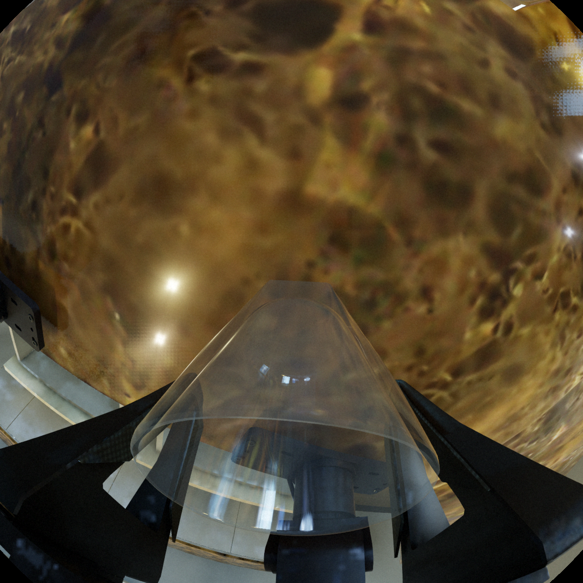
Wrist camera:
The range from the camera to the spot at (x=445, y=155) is 0.145 metres.
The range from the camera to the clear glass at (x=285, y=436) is 0.103 metres.
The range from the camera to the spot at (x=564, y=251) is 0.159 metres.
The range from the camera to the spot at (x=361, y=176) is 0.158 metres.
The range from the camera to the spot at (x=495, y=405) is 0.237 metres.
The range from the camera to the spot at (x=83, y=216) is 0.177 metres.
